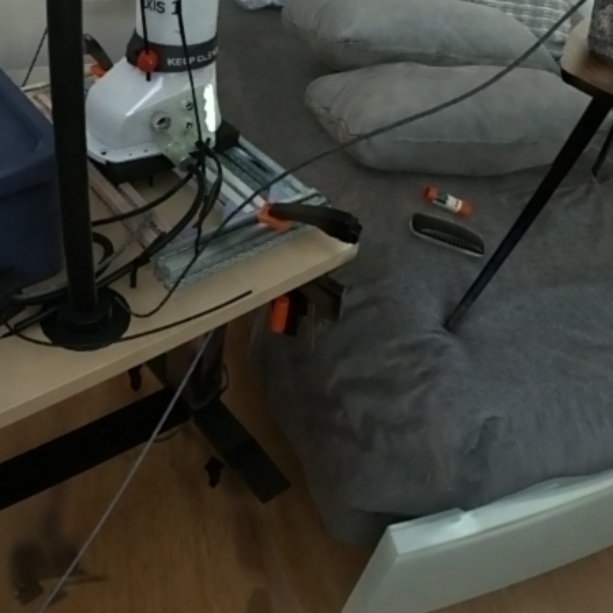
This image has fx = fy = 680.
A string stretched from point (x=349, y=168) to point (x=373, y=234) would measure 21 centimeters.
The camera depth at point (x=127, y=161) is 84 centimeters.
From the lens, point (x=241, y=267) is about 82 centimeters away.
Between point (x=349, y=168) and point (x=48, y=590), the nearer to the camera turns out to be point (x=48, y=590).
